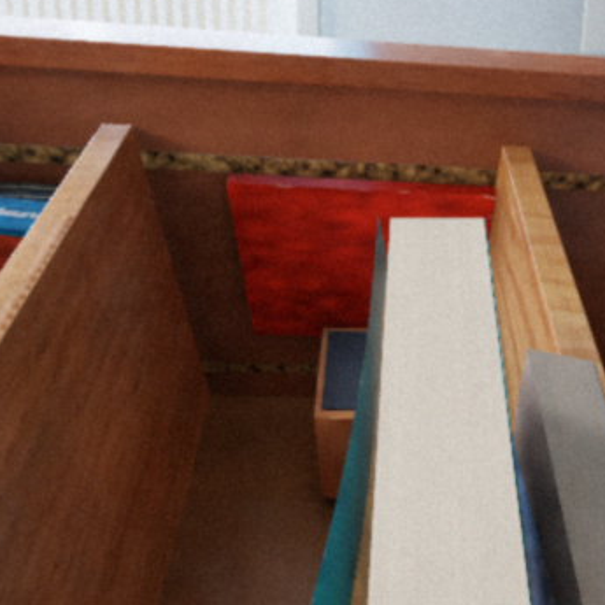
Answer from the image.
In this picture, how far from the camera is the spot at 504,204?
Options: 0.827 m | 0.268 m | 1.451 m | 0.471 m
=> 0.471 m
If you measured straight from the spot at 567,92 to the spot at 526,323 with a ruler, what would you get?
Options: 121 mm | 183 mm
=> 183 mm
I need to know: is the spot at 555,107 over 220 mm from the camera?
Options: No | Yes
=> Yes
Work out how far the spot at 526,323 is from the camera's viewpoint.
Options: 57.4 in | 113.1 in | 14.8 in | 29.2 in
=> 14.8 in
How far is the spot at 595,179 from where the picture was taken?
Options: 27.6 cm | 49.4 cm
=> 49.4 cm
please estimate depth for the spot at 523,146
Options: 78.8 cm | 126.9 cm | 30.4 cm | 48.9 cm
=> 48.9 cm
